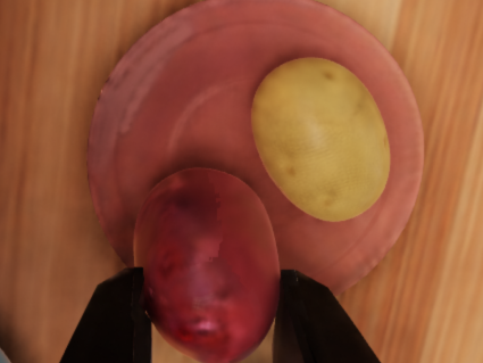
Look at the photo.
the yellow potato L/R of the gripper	right
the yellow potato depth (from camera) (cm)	14.9
